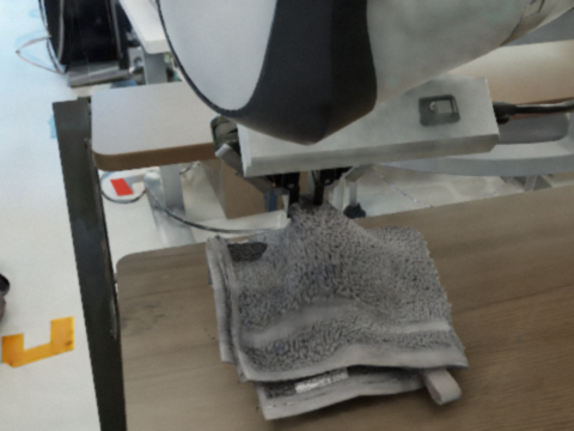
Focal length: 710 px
<question>How long would a straight line from the point at 458,354 to the grey towel @ 372,303 be?</question>
<answer>approximately 7 cm</answer>
<question>Can you tell if the grey towel @ 372,303 is more than 73 cm away from the camera?</question>
<answer>no</answer>
<question>How far back from the lens is the point at 508,340?</question>
<answer>approximately 56 cm</answer>
<question>From the camera's point of view, is the point at 458,354 or the point at 372,158 farther away?</question>
<answer>the point at 458,354</answer>
<question>Judging from the image, how far is the point at 533,177 from the point at 274,12?</question>
<answer>approximately 176 cm</answer>
<question>what is distance of the point at 533,177 to the camera</question>
<answer>approximately 184 cm</answer>
<question>What distance is there between the point at 392,195 and the point at 372,158?</question>
<answer>approximately 180 cm</answer>
